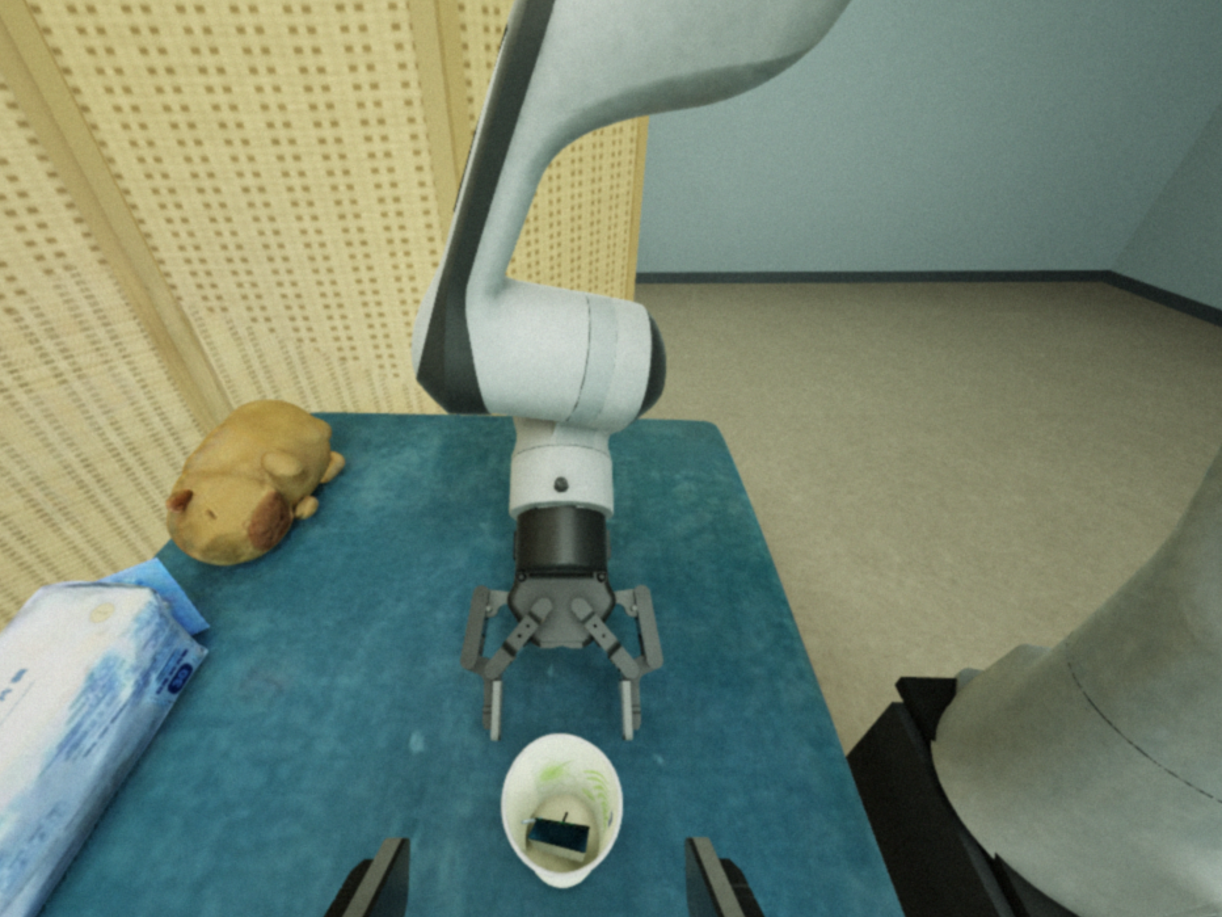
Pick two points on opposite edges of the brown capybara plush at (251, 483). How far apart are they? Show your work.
Physical size ≈ 12.7 cm
Edge pixels: (205, 437), (291, 523)
Size in pixels = √((291 − 205)² + (523 − 437)²) = 122 px
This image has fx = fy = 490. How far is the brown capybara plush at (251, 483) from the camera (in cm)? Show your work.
Distance from the camera = focal length × physical size ÷ size in pixels = 490 × 12.7 ÷ 122 = 51.0 cm
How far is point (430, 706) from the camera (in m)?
0.42
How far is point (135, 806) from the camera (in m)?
0.36
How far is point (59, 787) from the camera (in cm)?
32.5
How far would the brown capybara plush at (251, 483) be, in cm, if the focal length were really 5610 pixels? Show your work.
Distance from the camera = focal length × physical size ÷ size in pixels = 5610 × 12.7 ÷ 122 = 584.0 cm
